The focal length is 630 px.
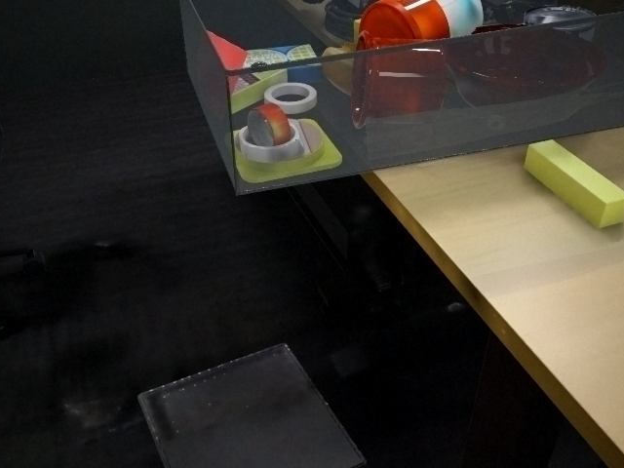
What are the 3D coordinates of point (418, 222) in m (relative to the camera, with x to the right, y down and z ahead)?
(0.086, -0.009, 0.510)

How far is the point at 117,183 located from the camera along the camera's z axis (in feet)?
7.037

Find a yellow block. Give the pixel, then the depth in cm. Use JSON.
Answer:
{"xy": [580, 185], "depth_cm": 50.5}

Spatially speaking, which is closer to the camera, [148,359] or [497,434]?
[497,434]

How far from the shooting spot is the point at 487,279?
1.487 ft

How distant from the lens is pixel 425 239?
505 millimetres

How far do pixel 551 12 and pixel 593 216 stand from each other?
0.402 metres

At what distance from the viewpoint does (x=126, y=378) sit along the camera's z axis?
1.471m

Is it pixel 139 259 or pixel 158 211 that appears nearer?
pixel 139 259

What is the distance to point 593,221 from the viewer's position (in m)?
0.501

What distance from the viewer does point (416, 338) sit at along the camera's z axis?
1.561 meters

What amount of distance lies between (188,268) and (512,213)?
137.4 centimetres

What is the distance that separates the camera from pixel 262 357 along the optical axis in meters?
1.312

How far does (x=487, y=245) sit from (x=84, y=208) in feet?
5.842

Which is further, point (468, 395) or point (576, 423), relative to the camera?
point (468, 395)

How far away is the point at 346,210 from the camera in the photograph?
1.636 metres

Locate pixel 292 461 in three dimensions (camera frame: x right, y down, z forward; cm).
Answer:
(-3.6, 40.5, 111.6)

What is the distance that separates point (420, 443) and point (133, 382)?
66.9cm
